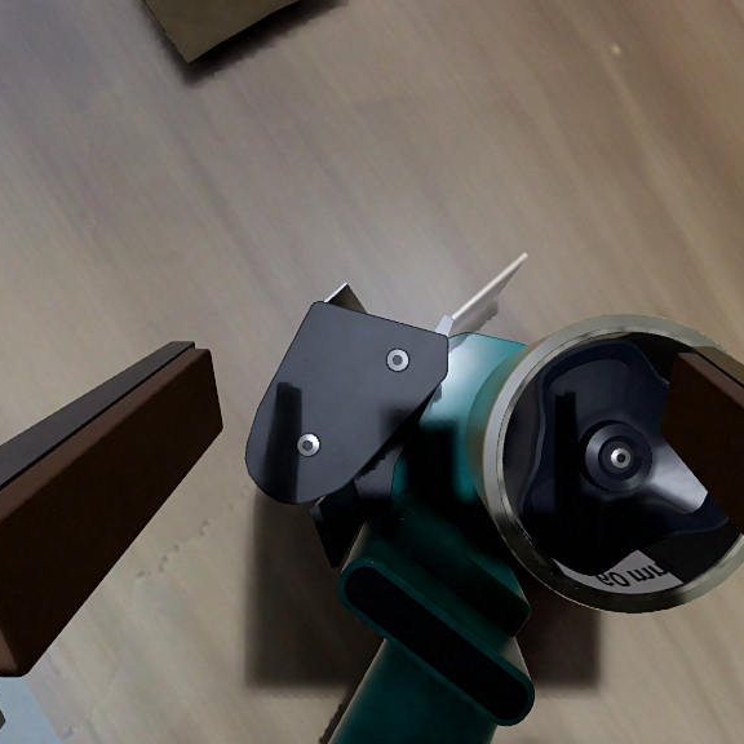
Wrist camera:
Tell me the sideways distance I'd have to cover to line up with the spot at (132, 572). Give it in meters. 0.129 m to the left
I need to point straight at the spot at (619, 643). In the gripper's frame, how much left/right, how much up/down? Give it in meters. 0.077 m to the right and 0.154 m down
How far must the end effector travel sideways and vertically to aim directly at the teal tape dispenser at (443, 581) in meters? 0.001 m to the right and 0.095 m down
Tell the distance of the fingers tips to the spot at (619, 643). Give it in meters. 0.189 m
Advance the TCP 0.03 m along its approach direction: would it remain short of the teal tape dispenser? yes
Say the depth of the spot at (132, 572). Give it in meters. 0.212 m
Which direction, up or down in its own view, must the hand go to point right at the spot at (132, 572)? down
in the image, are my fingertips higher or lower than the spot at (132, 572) higher
